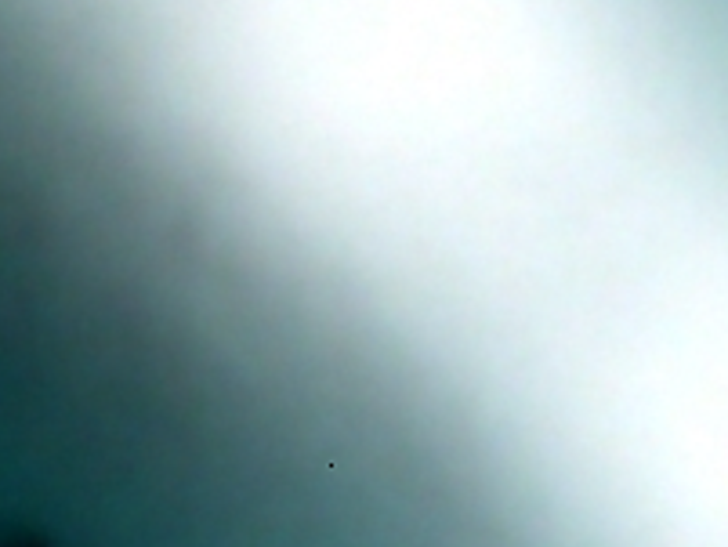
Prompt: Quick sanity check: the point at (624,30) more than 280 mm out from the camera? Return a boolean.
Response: false

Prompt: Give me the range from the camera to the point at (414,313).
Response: 153 mm

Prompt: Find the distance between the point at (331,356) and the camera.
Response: 153 mm

